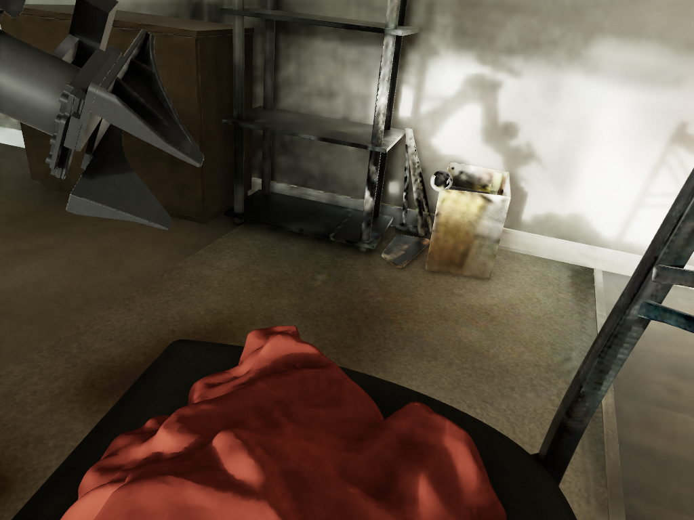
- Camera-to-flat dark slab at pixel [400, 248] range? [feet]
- 6.3 ft
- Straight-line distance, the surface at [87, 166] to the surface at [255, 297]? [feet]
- 3.8 ft
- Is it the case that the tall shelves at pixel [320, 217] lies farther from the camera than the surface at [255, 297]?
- Yes
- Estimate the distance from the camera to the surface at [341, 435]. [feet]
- 1.3 ft
